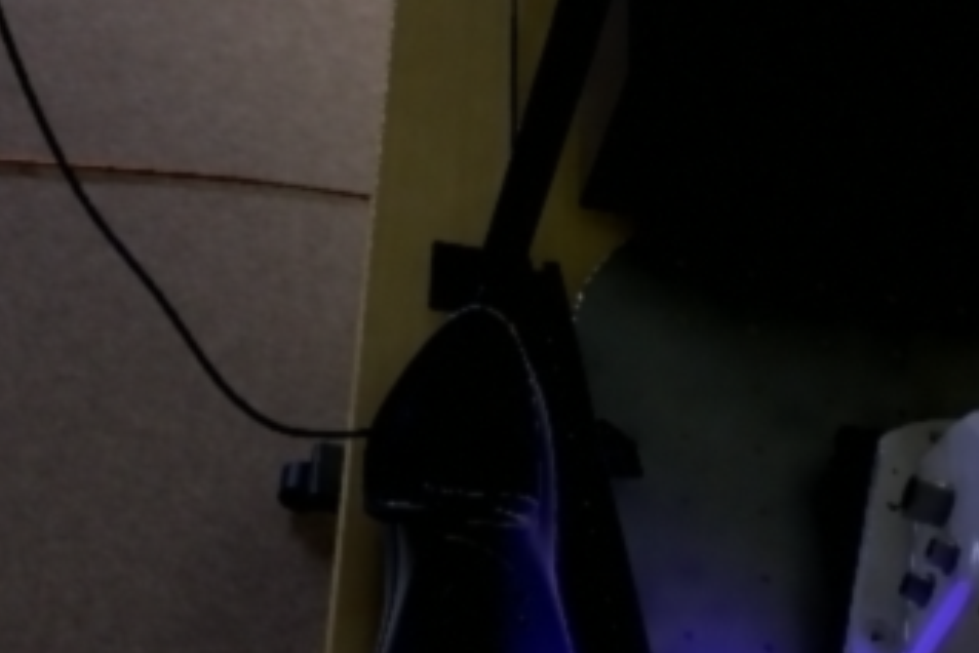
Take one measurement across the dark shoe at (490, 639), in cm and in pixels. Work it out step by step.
Real size ≈ 8.7 cm
Edges: (379, 639), (569, 639)
Apparent size = 569 - 379 = 190 px
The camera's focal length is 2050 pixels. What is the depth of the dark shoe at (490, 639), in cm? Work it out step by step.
Depth = focal length * real size / apparent size = 2050 * 8.7 / 190 = 93.9 cm
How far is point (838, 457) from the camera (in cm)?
105.9
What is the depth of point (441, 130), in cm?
120.2
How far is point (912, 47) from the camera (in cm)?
112.1
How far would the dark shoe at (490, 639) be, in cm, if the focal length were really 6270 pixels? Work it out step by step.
Depth = focal length * real size / apparent size = 6270 * 8.7 / 190 = 287.1 cm
